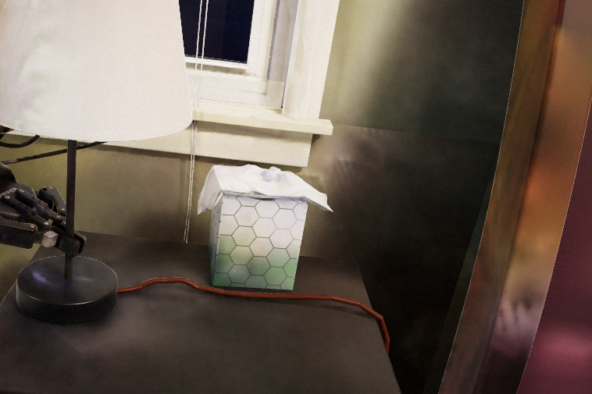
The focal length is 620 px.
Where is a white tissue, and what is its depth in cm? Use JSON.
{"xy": [253, 185], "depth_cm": 80.0}
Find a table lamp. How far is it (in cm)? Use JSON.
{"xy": [87, 62], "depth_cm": 56.9}
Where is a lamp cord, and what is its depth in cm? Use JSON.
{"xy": [233, 293], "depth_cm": 80.6}
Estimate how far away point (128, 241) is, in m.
0.924
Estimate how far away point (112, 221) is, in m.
1.053
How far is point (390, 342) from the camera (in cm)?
116.2
